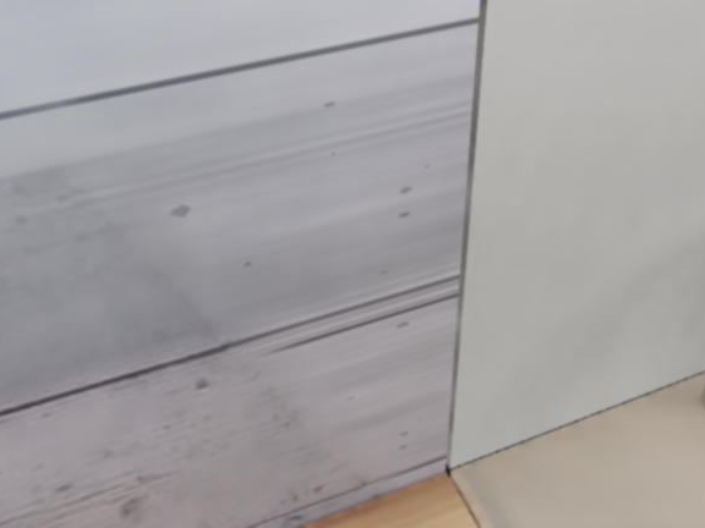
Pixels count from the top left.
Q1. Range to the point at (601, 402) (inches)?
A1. 13.4

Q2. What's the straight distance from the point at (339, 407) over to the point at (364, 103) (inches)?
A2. 4.8

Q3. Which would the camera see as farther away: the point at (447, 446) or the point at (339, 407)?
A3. point at (447, 446)

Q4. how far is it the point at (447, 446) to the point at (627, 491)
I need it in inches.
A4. 3.1

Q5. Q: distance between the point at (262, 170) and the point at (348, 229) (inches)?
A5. 1.4

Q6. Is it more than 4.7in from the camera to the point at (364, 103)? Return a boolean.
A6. true

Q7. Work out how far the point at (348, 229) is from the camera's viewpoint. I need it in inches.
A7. 8.5

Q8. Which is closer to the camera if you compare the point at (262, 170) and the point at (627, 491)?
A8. point at (262, 170)

